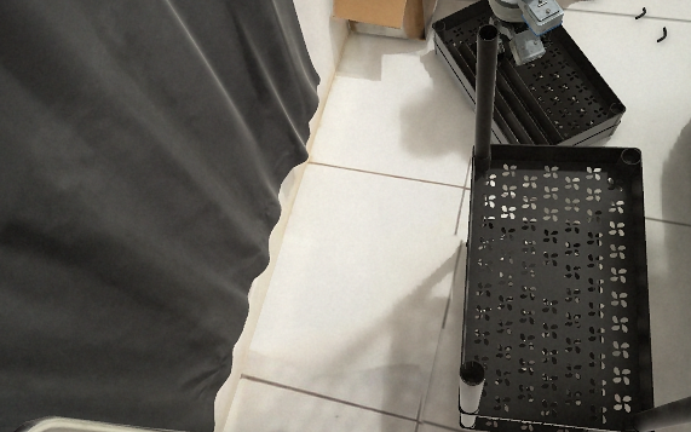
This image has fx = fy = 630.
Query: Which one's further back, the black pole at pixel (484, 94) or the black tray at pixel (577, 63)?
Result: The black tray.
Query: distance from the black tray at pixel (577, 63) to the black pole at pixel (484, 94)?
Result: 55.8 centimeters.
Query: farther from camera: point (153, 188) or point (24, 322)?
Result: Point (153, 188).
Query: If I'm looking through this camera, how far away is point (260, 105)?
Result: 86.0 centimeters.
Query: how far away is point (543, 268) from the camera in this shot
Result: 73.9 centimeters.
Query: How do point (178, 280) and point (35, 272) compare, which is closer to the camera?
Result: Point (35, 272).
